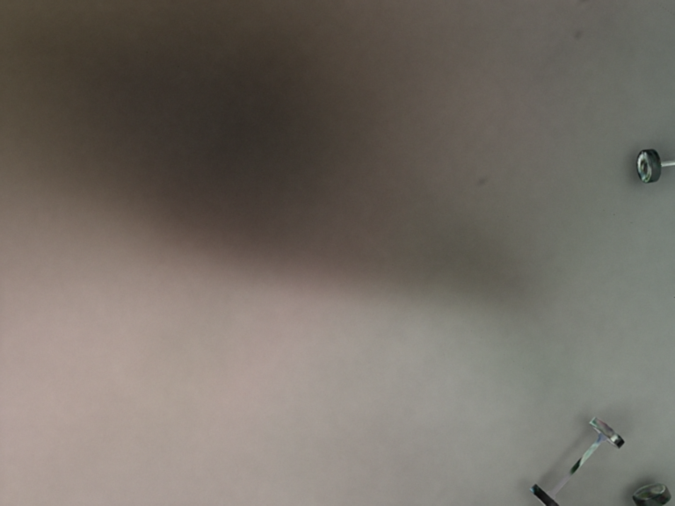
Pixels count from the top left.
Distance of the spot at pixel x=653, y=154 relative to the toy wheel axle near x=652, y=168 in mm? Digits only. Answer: 4
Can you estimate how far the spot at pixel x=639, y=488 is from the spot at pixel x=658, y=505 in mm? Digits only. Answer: 10
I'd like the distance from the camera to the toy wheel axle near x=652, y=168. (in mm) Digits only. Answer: 191
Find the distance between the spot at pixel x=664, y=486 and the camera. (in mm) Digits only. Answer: 186
